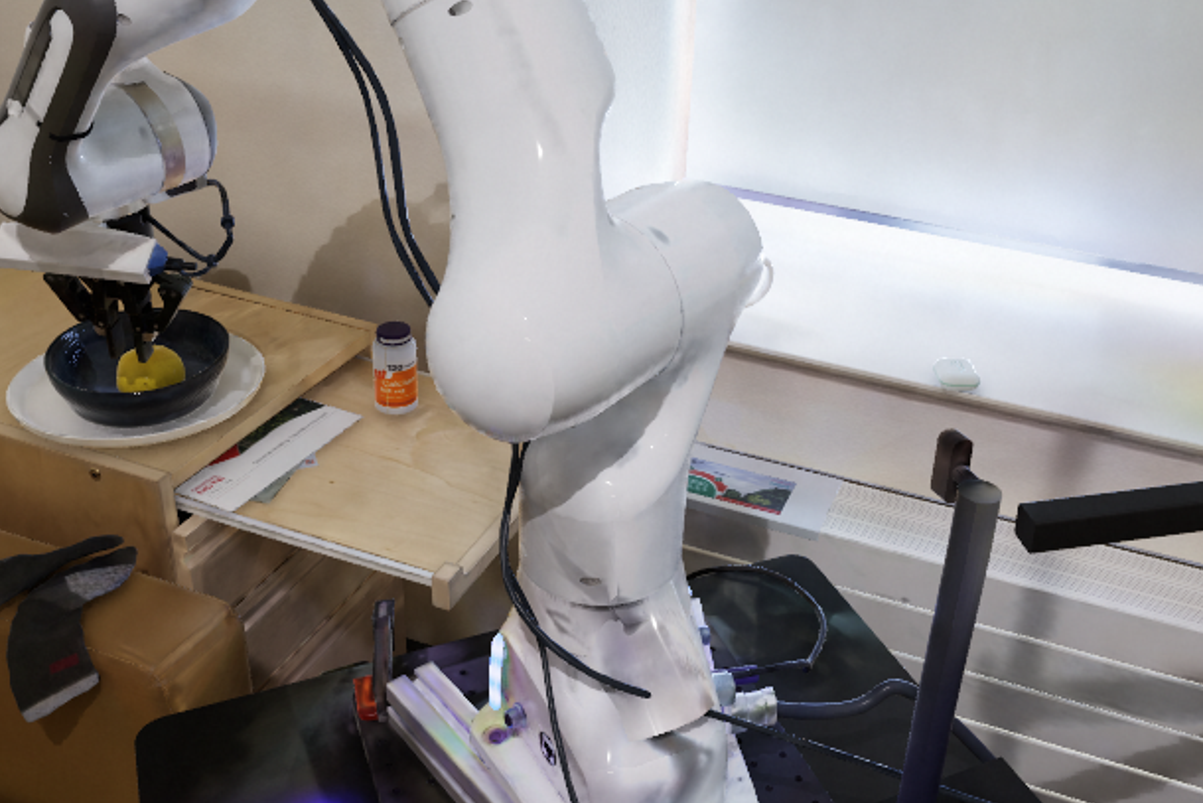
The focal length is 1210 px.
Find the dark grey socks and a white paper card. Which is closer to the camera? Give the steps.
Dark grey socks: at (50, 640), depth ≈ 106.9 cm
White paper card: at (271, 446), depth ≈ 135.2 cm
Comparison: 106.9 < 135.2
Closer: dark grey socks
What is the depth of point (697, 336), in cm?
73.4
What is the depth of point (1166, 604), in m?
1.356
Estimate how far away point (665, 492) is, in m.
0.760
